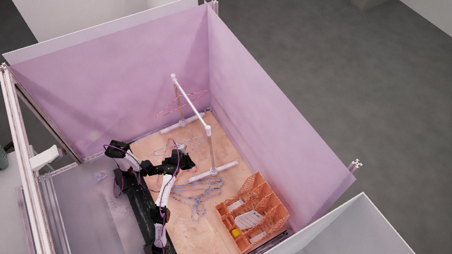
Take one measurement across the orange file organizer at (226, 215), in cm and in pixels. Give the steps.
True size ≈ 33.8 cm
Edges: (237, 192), (267, 236)
Size in the image = √((267 - 237)² + (236 - 192)²) = 53 px
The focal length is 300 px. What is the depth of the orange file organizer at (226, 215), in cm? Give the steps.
Distance = focal length · true size / size in the image = 300 · 33.8 / 53 = 191.3 cm
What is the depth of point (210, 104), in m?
2.534
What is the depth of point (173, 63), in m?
1.979
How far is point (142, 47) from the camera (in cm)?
175.8
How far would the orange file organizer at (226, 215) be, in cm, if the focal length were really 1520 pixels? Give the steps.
Distance = focal length · true size / size in the image = 1520 · 33.8 / 53 = 969.4 cm
